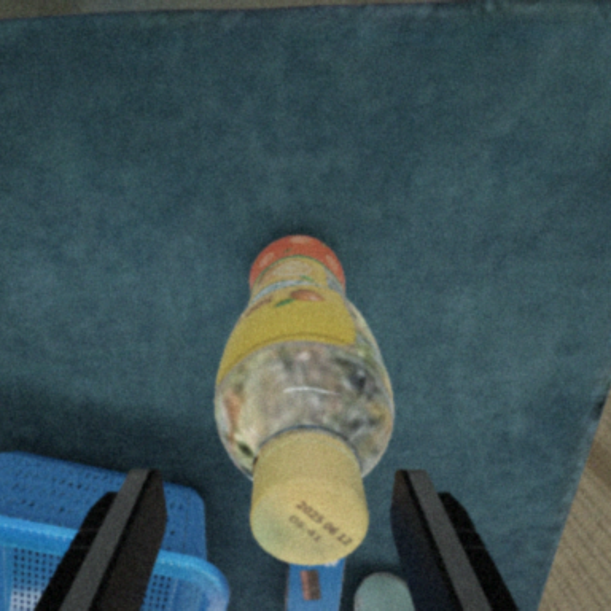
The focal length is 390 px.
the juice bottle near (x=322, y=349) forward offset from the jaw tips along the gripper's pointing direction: 0.032 m
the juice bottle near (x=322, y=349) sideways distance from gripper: Right: 0.014 m
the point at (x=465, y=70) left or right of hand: Right
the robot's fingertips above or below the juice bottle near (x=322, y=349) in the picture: Below
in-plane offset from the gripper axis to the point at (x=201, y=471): Left: 0.078 m, then down: 0.201 m
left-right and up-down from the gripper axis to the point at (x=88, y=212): Left: 0.144 m, then up: 0.046 m
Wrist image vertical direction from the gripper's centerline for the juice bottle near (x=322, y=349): Up
